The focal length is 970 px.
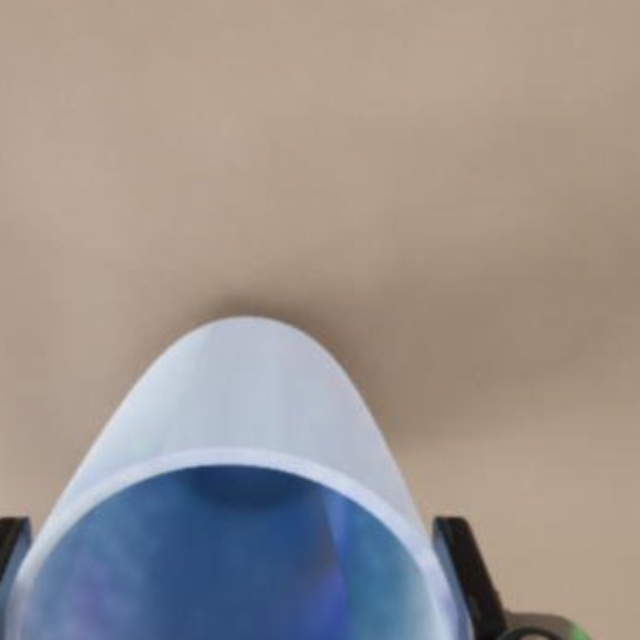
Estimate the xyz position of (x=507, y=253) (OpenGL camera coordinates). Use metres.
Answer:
(0.051, 0.019, -0.272)

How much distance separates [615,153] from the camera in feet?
0.87

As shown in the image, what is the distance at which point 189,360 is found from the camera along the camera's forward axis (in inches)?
8.48

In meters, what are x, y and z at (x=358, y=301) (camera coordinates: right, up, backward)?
(0.010, 0.006, -0.275)

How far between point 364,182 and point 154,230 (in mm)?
59

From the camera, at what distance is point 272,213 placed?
0.875 ft

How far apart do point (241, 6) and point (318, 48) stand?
23 millimetres

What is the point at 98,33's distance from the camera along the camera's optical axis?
25.1cm

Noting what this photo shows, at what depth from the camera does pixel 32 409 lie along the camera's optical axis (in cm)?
28.0

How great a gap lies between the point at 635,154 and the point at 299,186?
0.09 m

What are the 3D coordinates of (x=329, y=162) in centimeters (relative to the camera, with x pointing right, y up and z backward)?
(0.2, 4.3, -26.3)

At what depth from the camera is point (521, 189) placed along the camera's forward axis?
0.877ft

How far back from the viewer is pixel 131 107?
25.7 centimetres

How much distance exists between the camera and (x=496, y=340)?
0.916 feet

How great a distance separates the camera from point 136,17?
0.821 feet
